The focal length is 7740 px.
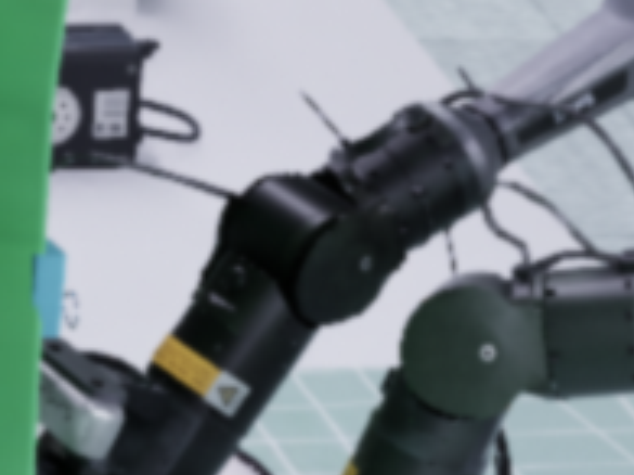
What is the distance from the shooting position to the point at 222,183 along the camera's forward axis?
14.506ft

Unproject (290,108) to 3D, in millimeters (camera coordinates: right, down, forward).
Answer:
(-15, -75, 4551)

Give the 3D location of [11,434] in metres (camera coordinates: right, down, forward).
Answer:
(-0.112, 0.072, 2.840)

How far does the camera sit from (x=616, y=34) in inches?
145.52

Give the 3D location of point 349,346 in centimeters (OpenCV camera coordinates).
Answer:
(1.8, 5.9, 419.6)

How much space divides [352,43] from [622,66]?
99.1cm

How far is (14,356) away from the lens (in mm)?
2832

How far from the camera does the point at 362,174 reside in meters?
3.628

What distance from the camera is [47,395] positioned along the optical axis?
357.4cm

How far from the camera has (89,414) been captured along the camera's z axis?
3.544m

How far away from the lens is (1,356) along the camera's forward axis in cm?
283.2

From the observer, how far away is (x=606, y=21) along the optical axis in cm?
370.7

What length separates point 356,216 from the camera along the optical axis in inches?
141.92
